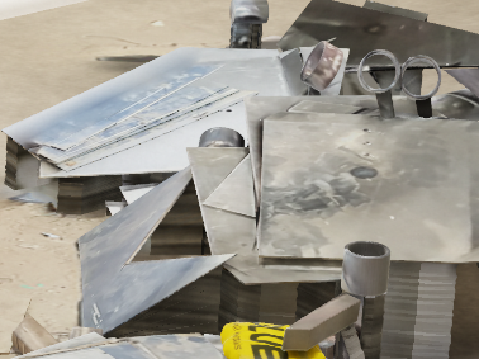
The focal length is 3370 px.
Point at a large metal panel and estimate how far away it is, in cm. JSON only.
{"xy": [314, 75], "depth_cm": 399.7}
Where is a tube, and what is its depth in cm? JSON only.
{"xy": [238, 8], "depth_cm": 418.3}
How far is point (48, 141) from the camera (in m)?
3.993
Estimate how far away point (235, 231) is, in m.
3.630
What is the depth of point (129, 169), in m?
3.927
